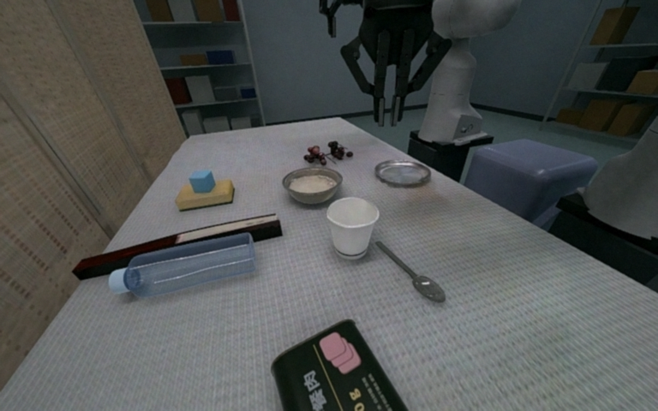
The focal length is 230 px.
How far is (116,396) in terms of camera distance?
0.733 ft

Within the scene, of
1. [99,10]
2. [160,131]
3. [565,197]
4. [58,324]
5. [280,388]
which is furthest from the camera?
[160,131]

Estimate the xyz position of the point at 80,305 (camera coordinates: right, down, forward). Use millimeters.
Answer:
(-337, 136, 311)

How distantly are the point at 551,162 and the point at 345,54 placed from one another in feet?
1.940

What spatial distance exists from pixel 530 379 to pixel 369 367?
0.167 meters

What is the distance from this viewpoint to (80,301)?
0.316 meters

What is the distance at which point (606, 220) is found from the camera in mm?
380

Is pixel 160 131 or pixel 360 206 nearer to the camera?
pixel 360 206

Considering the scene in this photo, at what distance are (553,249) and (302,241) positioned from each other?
1.311 ft

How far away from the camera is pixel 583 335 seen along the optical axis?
252mm

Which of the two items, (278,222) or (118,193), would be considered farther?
(118,193)

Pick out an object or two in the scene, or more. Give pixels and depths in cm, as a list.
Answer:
- clear blue plastic bottle (161,279): 29.2 cm
- yellow sponge (206,199): 49.4 cm
- spoon (419,282): 31.4 cm
- paper cup (360,221): 37.9 cm
- steel plate (404,173): 60.2 cm
- steel bowl (305,173): 56.0 cm

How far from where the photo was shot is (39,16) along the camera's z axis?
0.642 m

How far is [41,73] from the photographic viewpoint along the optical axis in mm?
582

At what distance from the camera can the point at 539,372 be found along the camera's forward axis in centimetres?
22.5

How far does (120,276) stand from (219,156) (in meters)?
0.550

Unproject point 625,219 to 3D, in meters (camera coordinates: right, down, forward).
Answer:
(0.468, 0.022, 0.362)

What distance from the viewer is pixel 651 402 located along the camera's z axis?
203mm
